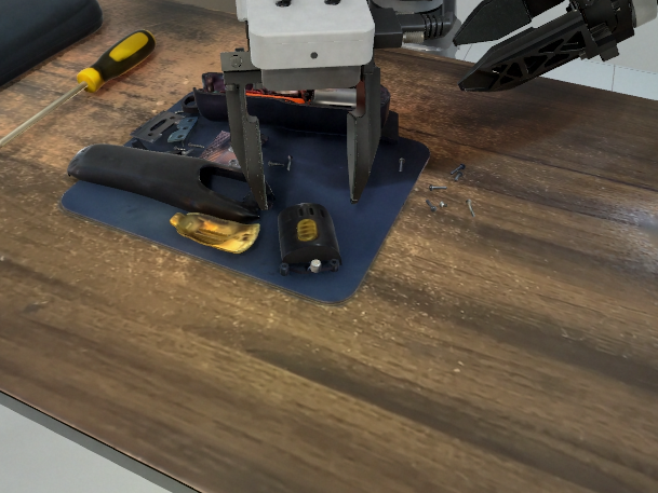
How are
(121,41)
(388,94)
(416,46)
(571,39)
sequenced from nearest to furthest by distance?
1. (571,39)
2. (388,94)
3. (121,41)
4. (416,46)

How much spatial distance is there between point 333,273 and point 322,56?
14.9cm

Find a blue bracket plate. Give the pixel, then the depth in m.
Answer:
(185, 138), 0.419 m

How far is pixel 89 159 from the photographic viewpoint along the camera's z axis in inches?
14.99

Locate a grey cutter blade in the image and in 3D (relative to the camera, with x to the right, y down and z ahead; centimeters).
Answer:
[172, 117], at (-12.9, -10.7, 44.5)

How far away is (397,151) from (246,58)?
17.8 cm

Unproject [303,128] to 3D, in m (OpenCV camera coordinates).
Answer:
(-0.020, -0.093, 0.425)

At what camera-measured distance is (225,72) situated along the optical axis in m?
0.28

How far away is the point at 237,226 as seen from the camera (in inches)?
13.76

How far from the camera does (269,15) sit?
211 millimetres

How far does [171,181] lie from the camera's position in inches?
14.20

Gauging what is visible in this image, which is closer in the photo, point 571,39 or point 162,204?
point 571,39

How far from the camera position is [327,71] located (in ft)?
0.73

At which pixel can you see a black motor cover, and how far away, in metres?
(310,252), 0.320 metres

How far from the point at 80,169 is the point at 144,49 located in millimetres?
184

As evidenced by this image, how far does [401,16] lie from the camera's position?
23.0 centimetres

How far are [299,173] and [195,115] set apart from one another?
4.67 inches

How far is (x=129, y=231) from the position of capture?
1.154 feet

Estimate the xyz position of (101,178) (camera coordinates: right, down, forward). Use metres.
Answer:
(-0.160, -0.048, 0.377)

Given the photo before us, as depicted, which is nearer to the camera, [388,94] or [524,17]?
[524,17]
